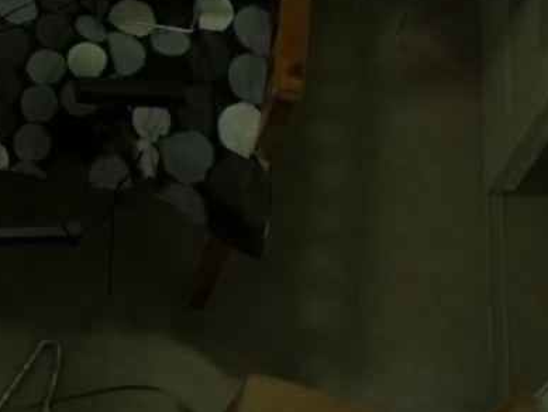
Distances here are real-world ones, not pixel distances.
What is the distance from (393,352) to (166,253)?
0.651 metres

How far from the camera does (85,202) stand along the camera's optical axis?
335.5 centimetres

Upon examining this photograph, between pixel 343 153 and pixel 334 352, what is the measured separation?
25.49 inches

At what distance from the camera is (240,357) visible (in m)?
3.227

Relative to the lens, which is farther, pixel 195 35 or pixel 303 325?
pixel 303 325

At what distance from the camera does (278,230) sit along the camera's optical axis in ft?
11.383

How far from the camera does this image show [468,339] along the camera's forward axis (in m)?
3.440

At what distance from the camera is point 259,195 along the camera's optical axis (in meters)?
2.734

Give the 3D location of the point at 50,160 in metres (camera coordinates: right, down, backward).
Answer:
(-0.478, -0.098, -2.691)

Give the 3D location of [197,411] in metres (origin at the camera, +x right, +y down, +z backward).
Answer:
(-0.187, 0.504, -3.115)

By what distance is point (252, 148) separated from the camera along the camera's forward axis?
2.699 meters

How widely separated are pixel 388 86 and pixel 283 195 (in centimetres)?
56.2

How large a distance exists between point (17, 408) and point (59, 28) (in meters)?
0.927

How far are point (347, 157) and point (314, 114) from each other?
16.5 cm

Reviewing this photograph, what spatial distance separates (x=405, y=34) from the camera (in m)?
4.001

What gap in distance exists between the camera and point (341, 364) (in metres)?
3.294

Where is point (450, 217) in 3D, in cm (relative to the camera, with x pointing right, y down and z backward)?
(50.2, 3.4, -365.0)

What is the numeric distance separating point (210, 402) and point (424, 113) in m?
1.205

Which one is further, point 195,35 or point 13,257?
point 13,257

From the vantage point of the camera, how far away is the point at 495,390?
3376 mm
